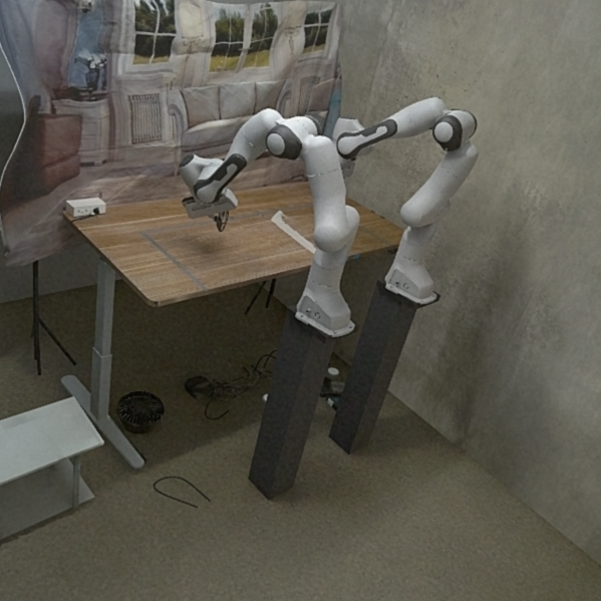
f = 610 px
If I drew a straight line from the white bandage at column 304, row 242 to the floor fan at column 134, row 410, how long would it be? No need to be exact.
1.1 metres

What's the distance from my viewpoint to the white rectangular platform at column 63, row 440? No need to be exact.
2.2 metres

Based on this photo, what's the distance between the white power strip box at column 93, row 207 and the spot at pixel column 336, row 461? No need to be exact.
1.5 metres

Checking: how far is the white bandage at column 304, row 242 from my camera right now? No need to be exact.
2.7 metres

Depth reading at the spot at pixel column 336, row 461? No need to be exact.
2.8 metres

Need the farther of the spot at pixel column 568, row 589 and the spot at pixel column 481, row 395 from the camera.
the spot at pixel column 481, row 395

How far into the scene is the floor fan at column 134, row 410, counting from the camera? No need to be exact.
2.7 metres

